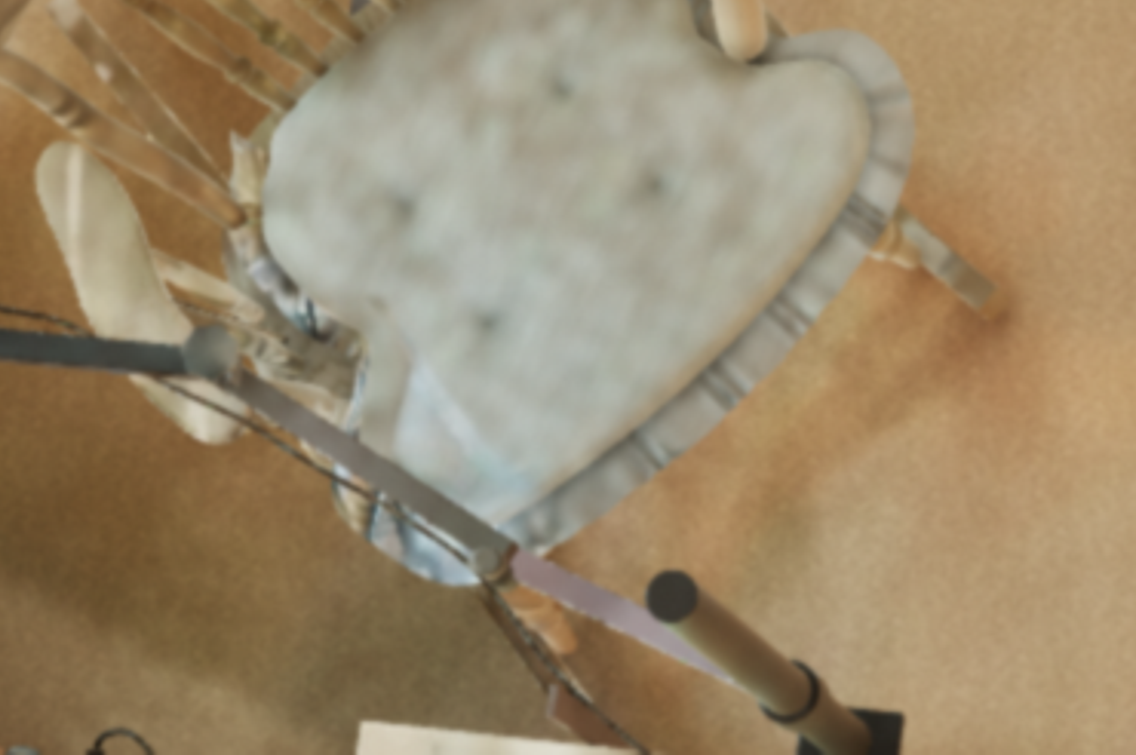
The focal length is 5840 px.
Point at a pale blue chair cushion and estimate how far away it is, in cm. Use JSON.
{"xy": [569, 247], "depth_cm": 435.0}
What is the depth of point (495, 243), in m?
4.361
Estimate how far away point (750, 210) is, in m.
4.317
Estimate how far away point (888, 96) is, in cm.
435.7
